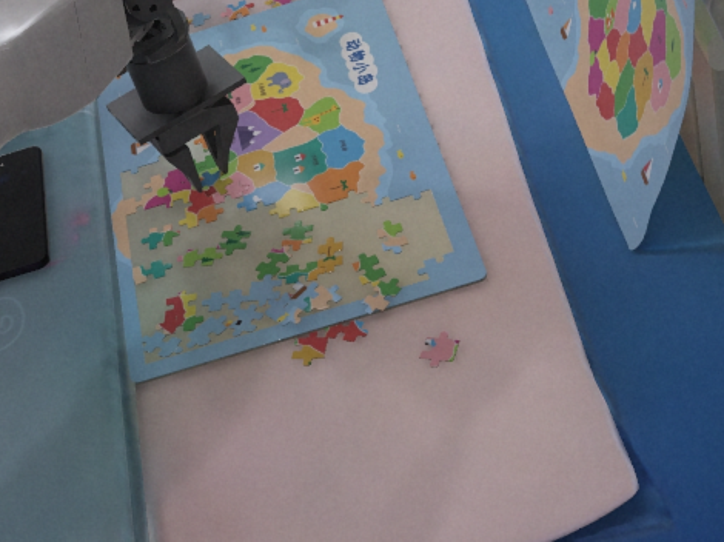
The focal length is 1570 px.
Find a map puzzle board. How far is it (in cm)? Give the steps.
Pixel: (347, 94)
Endpoints: (112, 224), (431, 128)
Size in pixels = sqrt((431 - 112)**2 + (224 - 128)**2) = 333 px
Real size ~ 29.8 cm
Distance from the camera = focal length * real size / size in pixels = 1570 * 29.8 / 333 = 140.5 cm
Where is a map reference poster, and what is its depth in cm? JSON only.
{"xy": [610, 23], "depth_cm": 132.8}
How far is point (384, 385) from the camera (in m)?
1.191
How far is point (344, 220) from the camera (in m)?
1.333
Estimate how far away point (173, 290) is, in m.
1.327
